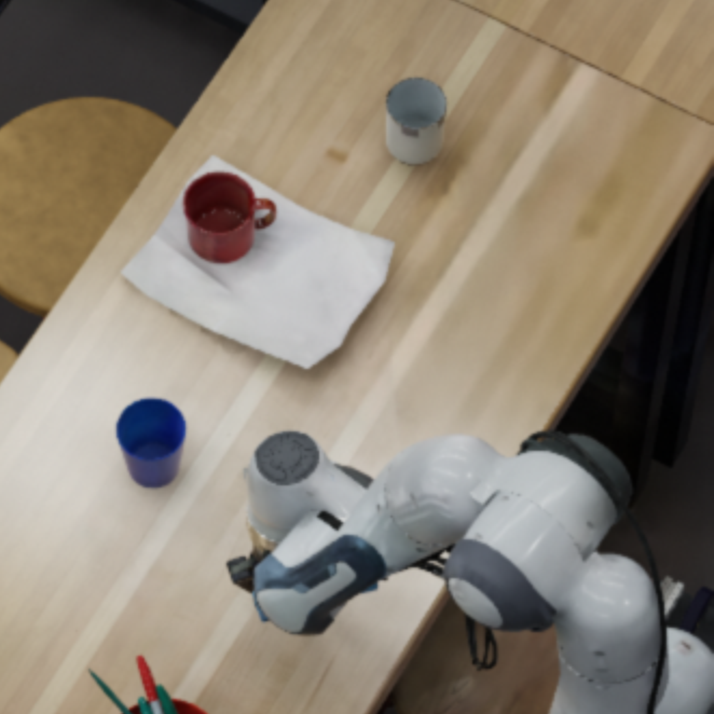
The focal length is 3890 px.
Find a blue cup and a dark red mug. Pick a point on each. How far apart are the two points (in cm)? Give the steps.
Blue cup: pixel (143, 430), depth ≈ 456.8 cm
Dark red mug: pixel (216, 210), depth ≈ 473.0 cm
Difference across the image ≈ 28.1 cm
Depth difference = 473.0 - 456.8 = 16.2 cm
Straight-line distance = √(difference across the image² + depth difference²) = √(28.1² + 16.2²) = 32.4 cm
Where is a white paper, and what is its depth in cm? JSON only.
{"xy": [298, 298], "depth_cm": 466.2}
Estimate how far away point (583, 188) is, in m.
4.735
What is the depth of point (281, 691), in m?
4.445
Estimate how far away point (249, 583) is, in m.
4.406
